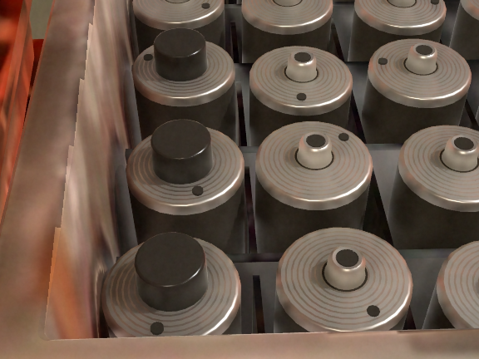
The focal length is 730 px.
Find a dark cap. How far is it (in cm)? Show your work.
Position in the image: (180, 63)
Opposite edges: (154, 56), (206, 52)
Apparent span = sqrt((206 - 154)**2 + (56 - 52)**2) = 52 px
Actual span ~ 1.7 cm
Depth = focal length * actual span / apparent span = 730 * 1.7 / 52 = 23.9 cm
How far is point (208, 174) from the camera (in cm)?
20.3
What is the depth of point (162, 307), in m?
0.170
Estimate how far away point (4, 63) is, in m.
0.471
